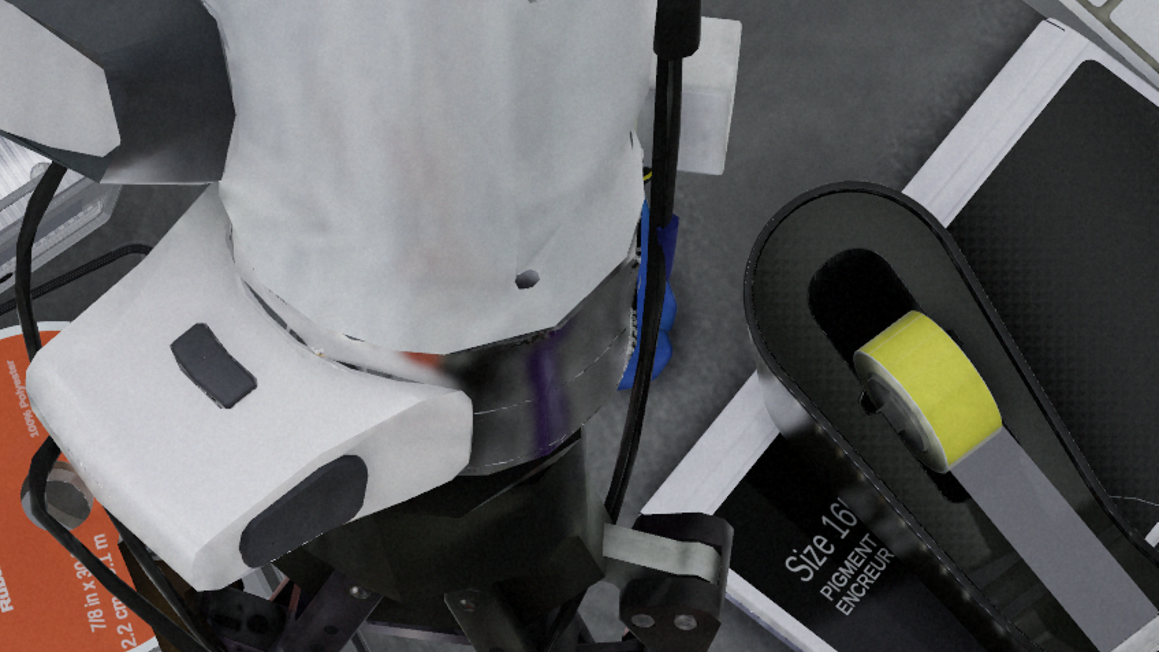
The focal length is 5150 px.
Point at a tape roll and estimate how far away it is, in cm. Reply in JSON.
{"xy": [935, 372], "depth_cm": 140.2}
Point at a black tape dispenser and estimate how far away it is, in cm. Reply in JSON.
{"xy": [1055, 633], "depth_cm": 140.2}
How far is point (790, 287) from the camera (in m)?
1.410
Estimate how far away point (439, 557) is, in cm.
112.7
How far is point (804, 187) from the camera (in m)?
1.500
